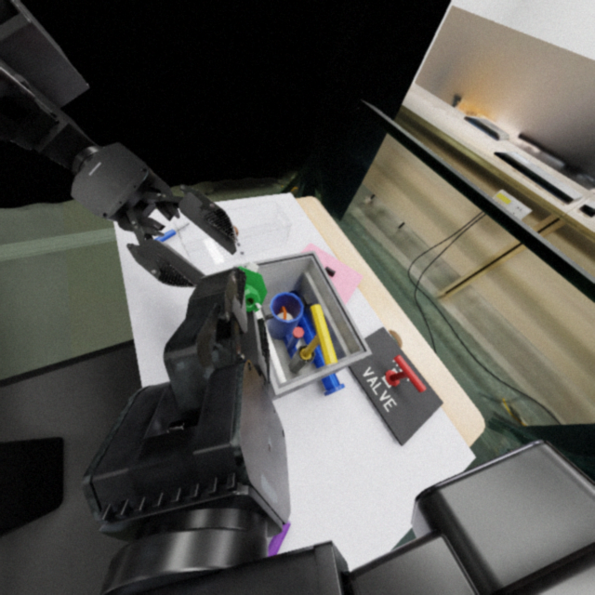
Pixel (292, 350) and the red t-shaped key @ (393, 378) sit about 21.1 cm from each other.
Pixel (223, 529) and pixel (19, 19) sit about 43.3 cm from each other.
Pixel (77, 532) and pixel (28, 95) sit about 77.6 cm from each other.
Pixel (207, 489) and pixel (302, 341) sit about 37.8 cm from each other.
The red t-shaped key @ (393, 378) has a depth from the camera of 41.7 cm.
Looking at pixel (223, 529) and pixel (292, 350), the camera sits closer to pixel (223, 529).
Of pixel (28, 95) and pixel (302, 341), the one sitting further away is pixel (302, 341).
